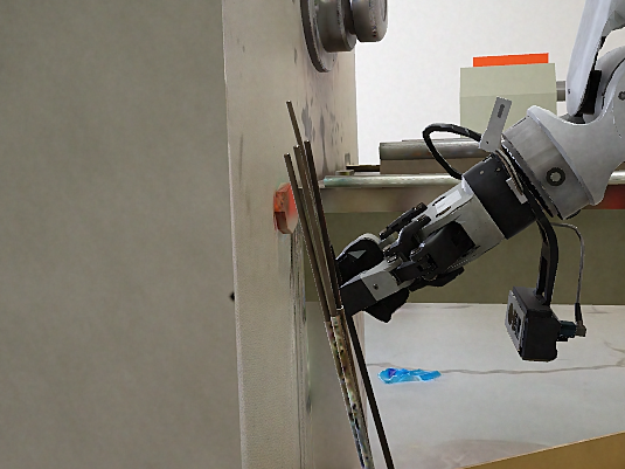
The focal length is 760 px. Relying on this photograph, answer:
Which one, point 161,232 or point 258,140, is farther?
point 258,140

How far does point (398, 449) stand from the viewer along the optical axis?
1.77m

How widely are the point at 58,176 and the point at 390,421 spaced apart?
137.0 cm

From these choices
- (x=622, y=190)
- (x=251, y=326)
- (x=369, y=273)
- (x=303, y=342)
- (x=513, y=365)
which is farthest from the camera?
(x=513, y=365)

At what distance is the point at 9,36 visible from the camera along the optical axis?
29.96 inches

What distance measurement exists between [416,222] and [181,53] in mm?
323

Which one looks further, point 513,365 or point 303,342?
point 513,365

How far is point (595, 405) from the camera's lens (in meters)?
1.98

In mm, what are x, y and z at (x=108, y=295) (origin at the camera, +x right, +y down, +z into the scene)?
(-204, 61, 767)

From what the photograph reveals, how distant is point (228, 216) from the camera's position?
0.73 metres

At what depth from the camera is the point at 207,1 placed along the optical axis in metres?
0.71

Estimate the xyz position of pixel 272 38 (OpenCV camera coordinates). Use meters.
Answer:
(-0.045, -0.223, 0.861)

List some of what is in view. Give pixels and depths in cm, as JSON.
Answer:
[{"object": "black rod", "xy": [366, 380], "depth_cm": 57.7}, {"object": "stepped metal cylinder", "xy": [369, 5], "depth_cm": 99.7}]

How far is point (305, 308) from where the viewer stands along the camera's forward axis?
1.00 m

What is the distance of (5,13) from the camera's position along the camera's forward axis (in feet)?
2.49

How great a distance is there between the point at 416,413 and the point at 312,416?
1.02 m

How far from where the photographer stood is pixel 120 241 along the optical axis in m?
0.76

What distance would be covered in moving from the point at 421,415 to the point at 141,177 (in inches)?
55.41
